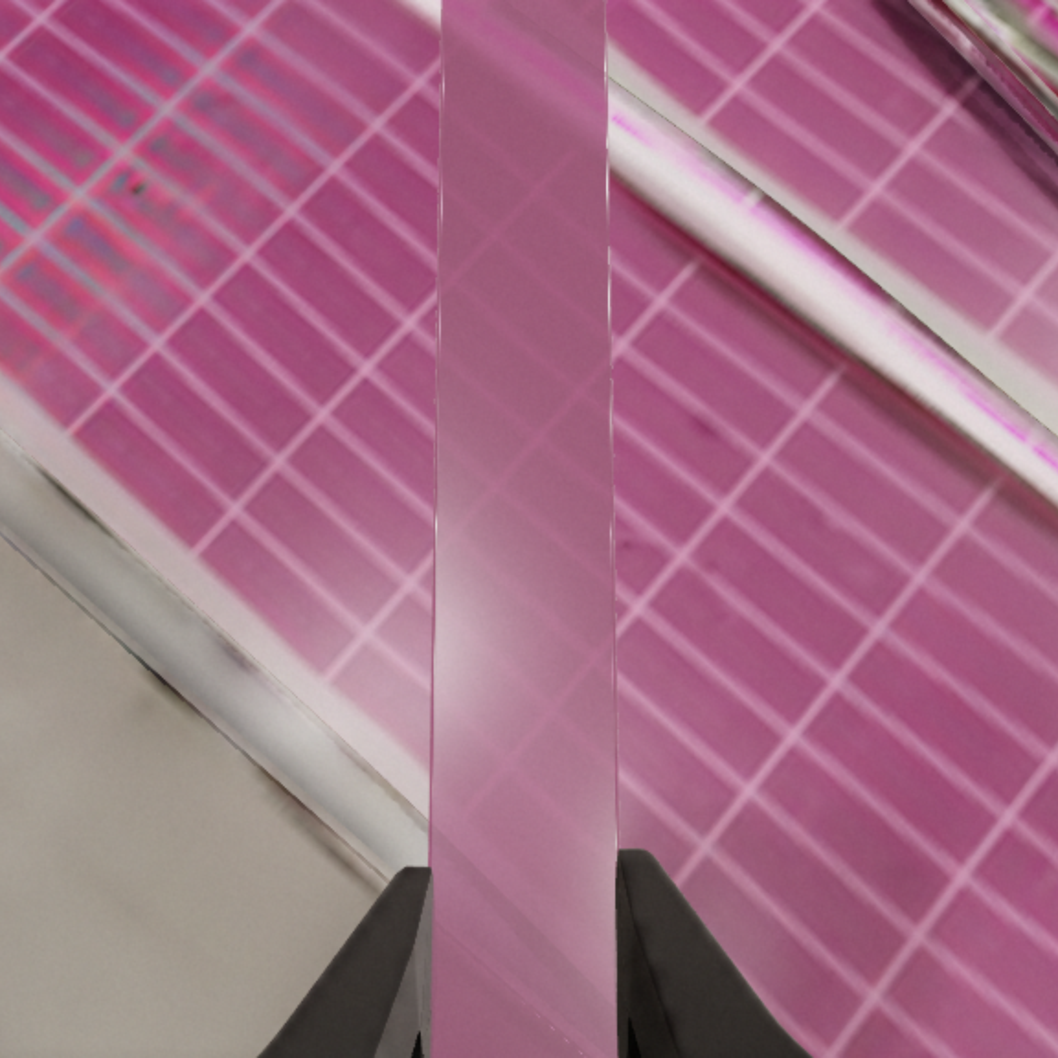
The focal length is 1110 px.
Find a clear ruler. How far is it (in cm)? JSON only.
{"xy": [537, 970], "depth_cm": 10.6}
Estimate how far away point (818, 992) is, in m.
0.16
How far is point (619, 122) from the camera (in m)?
0.20
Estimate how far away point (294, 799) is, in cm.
16.4
